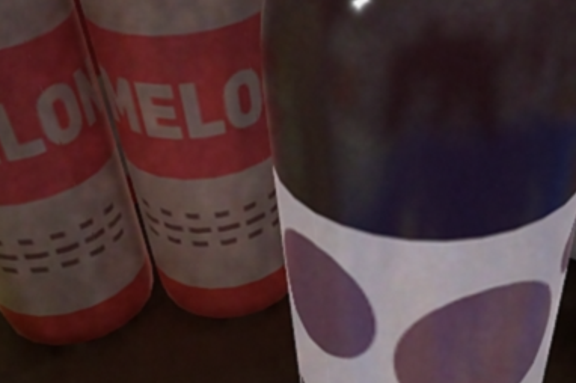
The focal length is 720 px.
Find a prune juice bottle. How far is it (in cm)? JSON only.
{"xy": [400, 41], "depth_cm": 10.6}
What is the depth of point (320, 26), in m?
0.110
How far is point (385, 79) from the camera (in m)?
0.108
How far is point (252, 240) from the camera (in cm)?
25.6
